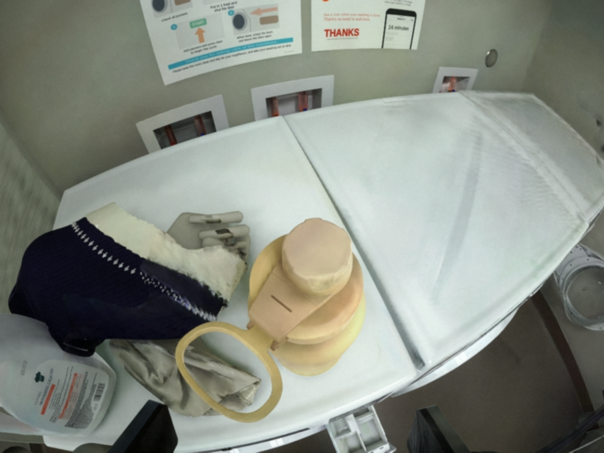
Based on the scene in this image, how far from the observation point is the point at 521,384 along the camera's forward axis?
1094mm

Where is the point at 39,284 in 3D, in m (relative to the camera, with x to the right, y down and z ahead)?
(-0.335, 0.074, 0.217)

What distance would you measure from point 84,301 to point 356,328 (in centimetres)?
30.8

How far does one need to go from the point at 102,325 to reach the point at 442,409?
1.615 meters

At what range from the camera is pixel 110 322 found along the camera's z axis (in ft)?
0.835

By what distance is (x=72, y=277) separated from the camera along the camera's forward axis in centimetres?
23.6

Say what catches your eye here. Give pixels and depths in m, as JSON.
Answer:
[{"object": "navy knit garment", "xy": [65, 288], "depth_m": 0.229}]

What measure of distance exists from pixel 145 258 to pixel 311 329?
10.27 inches

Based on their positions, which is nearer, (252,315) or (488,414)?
(252,315)

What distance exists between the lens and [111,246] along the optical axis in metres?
0.287

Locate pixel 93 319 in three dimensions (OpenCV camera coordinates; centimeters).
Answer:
(-25.8, 11.5, 24.6)

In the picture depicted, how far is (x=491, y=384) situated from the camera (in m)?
1.138

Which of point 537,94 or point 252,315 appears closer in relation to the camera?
point 252,315

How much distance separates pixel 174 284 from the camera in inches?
11.69

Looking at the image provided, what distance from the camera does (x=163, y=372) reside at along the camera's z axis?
281 millimetres

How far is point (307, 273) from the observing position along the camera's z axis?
5.26 inches

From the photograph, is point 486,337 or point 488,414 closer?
point 486,337

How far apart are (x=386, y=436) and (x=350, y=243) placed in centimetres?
149.1
